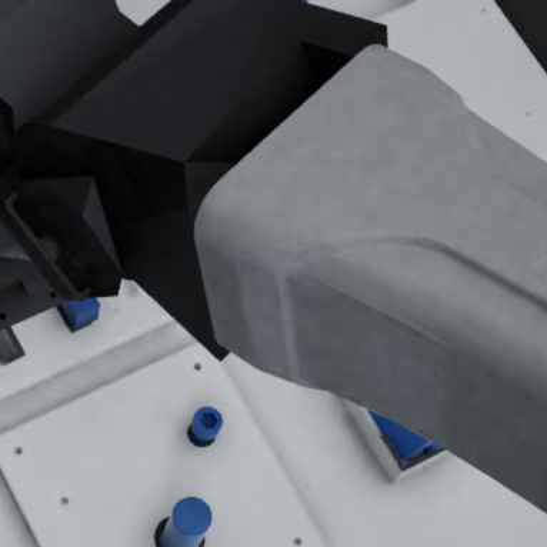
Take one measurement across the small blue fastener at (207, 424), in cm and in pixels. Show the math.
Actual size ≈ 1.5 cm
Edges: (207, 407), (207, 442)
Size in the image = 442 - 407 = 35 px
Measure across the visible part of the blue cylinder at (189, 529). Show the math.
Actual size ≈ 1.7 cm
Edges: (168, 519), (203, 536)
Size in the image = √((203 - 168)² + (536 - 519)²) = 39 px
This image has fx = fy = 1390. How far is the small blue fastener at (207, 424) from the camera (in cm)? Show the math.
Distance = focal length × actual size / size in the image = 1390 × 1.5 / 35 = 59.6 cm
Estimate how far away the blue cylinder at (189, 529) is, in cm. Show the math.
Distance = focal length × actual size / size in the image = 1390 × 1.7 / 39 = 60.6 cm
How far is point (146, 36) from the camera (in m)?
0.33
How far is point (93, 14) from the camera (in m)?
0.36
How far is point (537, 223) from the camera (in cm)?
27.0
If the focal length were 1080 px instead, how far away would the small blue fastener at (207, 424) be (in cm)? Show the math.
Distance = focal length × actual size / size in the image = 1080 × 1.5 / 35 = 46.3 cm
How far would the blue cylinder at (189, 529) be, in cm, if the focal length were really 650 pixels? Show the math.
Distance = focal length × actual size / size in the image = 650 × 1.7 / 39 = 28.3 cm
